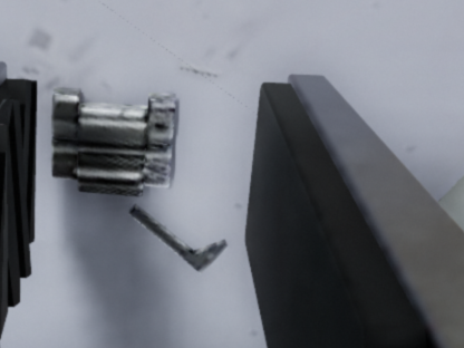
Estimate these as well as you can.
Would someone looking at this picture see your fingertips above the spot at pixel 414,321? yes
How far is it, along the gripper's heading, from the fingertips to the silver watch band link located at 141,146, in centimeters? roughly 2.6 centimeters
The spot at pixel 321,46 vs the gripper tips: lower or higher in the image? higher
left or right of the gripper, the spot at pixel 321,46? right
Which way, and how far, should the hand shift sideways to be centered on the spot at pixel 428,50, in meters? right by 0.039 meters
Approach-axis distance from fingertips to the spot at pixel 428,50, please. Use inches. roughly 1.1 inches
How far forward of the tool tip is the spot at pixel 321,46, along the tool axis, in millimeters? roughly 29 millimeters
